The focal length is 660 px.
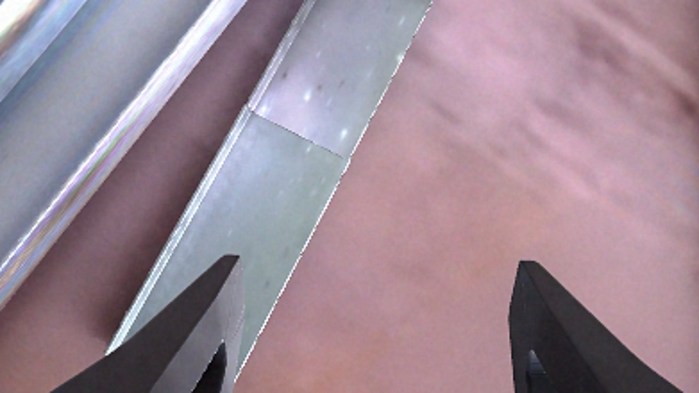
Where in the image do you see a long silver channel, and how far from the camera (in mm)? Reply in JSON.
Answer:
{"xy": [16, 163], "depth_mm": 191}

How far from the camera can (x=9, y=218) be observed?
0.190 metres

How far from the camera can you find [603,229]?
19.1 cm

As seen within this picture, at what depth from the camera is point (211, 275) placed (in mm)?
107

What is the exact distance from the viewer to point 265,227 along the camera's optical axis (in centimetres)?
18.9

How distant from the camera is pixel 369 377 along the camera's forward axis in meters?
0.187

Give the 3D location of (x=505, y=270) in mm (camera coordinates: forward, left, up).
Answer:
(190, -44, -21)

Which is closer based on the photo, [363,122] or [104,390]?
[104,390]

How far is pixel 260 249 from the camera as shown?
0.619 feet

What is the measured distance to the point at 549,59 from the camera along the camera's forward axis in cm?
19.6

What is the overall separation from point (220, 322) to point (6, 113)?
12.7 cm

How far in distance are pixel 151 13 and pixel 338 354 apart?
114 millimetres

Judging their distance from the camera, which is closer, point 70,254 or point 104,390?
point 104,390

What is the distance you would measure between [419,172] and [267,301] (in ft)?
0.184

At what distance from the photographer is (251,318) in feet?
0.613

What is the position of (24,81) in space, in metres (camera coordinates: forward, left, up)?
(0.194, 0.096, 0.034)

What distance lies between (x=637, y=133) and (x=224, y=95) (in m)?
0.123
